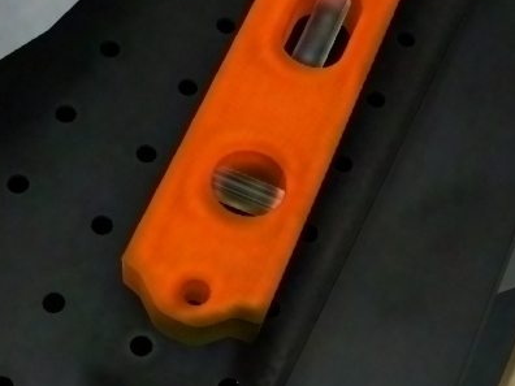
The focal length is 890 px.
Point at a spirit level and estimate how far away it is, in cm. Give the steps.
Location: (265, 172)
Edge pixels: (206, 92), (336, 147)
Size in pixels = √((336 - 206)² + (147 - 92)²) = 141 px
Physical size ≈ 3.8 cm
Distance = focal length · physical size / size in pixels = 890 · 3.8 / 141 = 24.0 cm
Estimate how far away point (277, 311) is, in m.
0.243
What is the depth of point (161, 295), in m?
0.219
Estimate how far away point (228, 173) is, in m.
0.236
